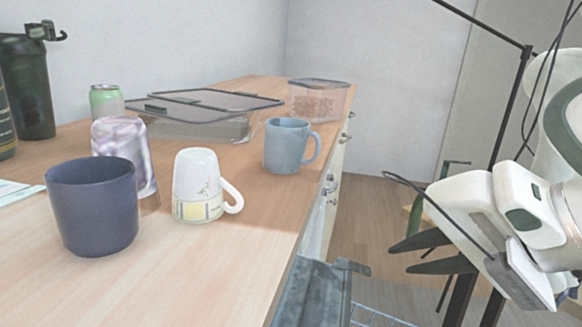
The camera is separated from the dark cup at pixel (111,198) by 0.3m.
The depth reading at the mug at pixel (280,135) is 0.6m.
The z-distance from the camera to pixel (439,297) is 1.7m.
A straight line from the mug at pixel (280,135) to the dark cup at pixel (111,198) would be 0.3m long.
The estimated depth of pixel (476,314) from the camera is 1.6m.
